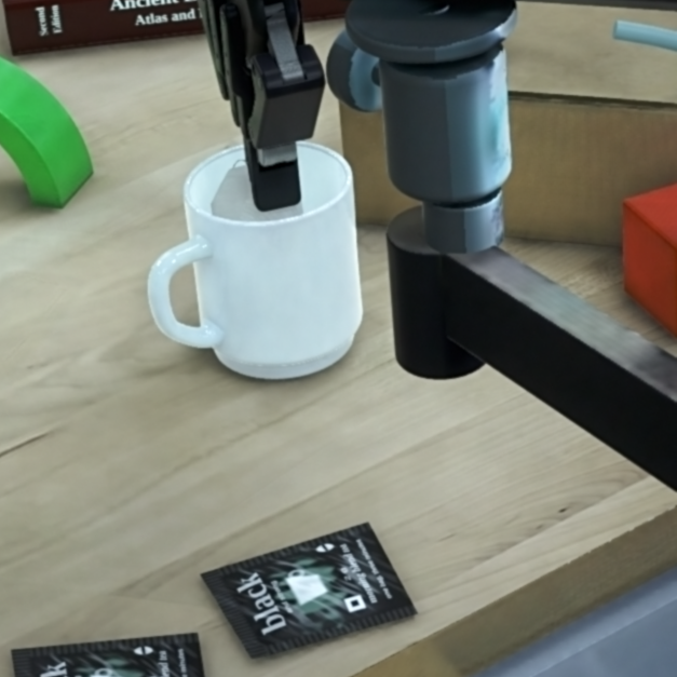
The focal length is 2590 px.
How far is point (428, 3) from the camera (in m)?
0.70
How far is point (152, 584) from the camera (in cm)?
110.2
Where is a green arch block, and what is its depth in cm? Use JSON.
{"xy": [48, 176], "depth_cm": 138.0}
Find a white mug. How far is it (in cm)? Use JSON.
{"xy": [268, 330], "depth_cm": 120.1}
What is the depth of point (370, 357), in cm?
123.0
